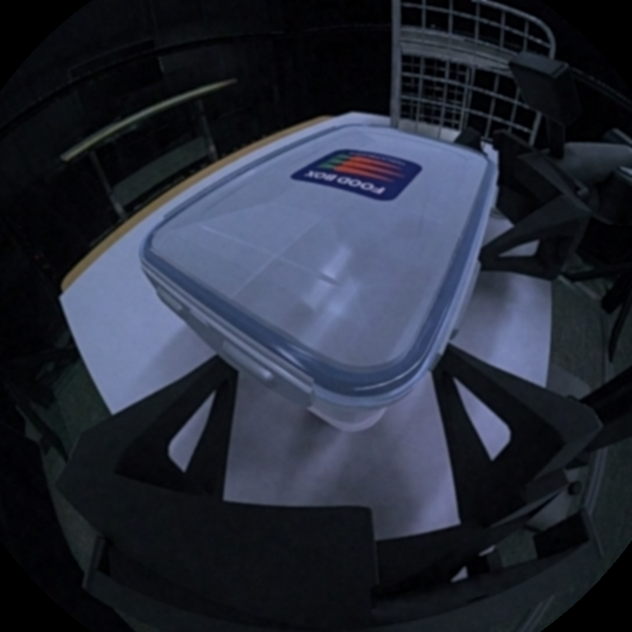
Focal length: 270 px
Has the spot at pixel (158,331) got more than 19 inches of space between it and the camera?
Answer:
No.
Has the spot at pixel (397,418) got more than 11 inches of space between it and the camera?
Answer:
No.
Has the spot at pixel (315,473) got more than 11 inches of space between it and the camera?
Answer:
No.
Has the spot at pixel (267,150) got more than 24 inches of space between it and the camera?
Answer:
No.
